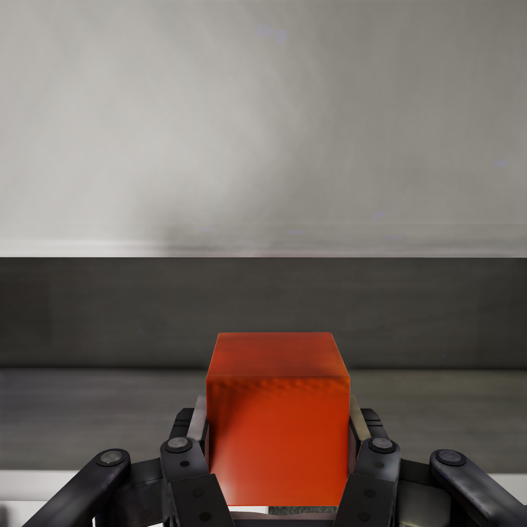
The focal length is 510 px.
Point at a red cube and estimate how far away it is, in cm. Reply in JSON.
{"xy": [250, 411], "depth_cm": 17.5}
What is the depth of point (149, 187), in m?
0.160
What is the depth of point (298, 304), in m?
0.368
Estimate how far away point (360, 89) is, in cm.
15.4
